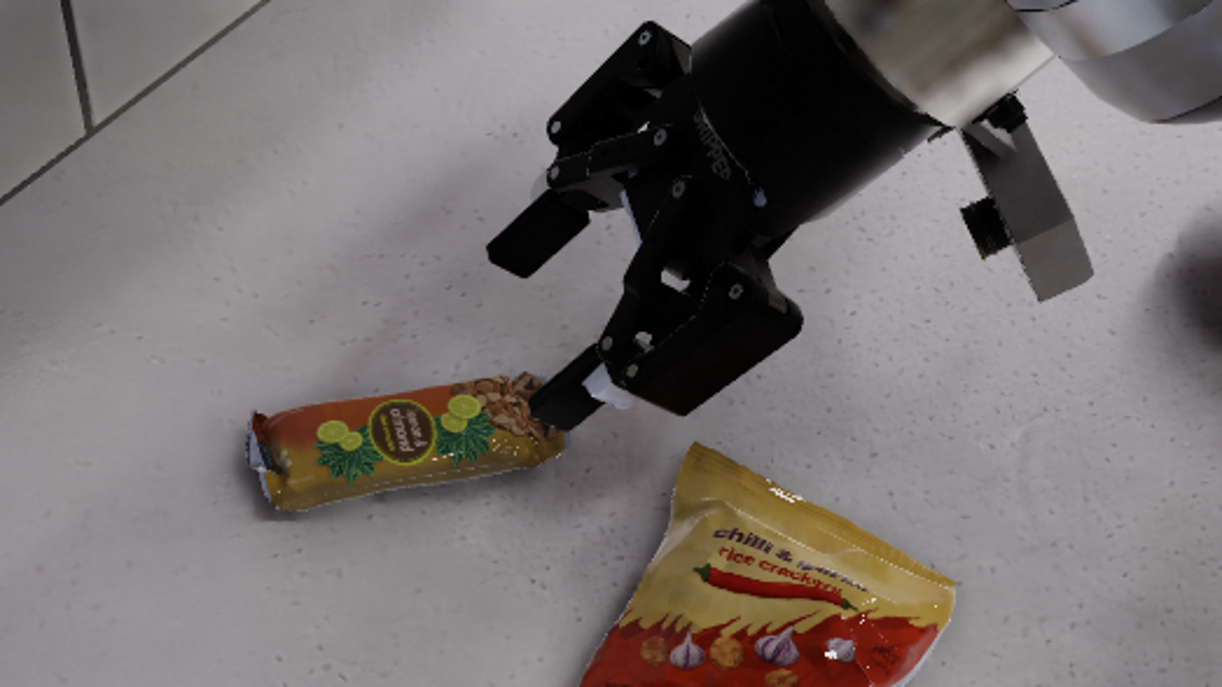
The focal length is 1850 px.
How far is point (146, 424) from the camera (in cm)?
75.4
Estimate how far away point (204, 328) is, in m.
0.783
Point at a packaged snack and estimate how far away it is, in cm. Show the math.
Location: (349, 456)
Edge pixels: (401, 392), (414, 485)
Span in the image = √((414 − 401)² + (485 − 392)²) = 94 px
Actual span ≈ 3.8 cm
Depth = focal length × actual span ÷ span in the image = 1850 × 3.8 ÷ 94 = 74.8 cm
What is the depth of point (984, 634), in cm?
70.8
